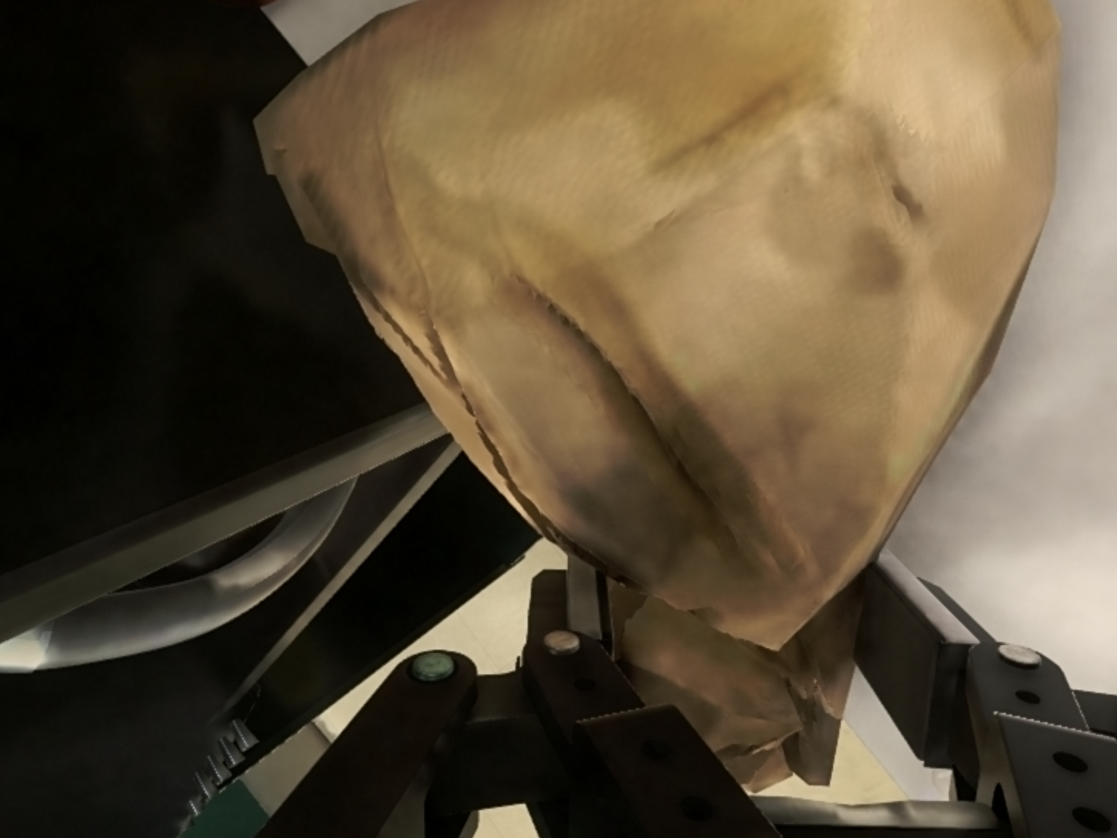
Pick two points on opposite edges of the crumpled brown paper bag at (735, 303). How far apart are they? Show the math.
Physical span ≈ 10.9 cm
Opposite edges: (490, 482), (1059, 67)
Span in pixels = √((1059 − 490)² + (482 − 67)²) = 704 px
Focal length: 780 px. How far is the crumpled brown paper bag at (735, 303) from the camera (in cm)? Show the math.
Depth = focal length × physical span / span in pixels = 780 × 10.9 / 704 = 12.1 cm
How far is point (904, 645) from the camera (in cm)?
12.9
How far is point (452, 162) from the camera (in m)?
0.128
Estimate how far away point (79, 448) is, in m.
0.140
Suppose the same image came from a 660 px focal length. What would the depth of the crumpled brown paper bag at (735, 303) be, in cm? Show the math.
Depth = focal length × physical span / span in pixels = 660 × 10.9 / 704 = 10.2 cm
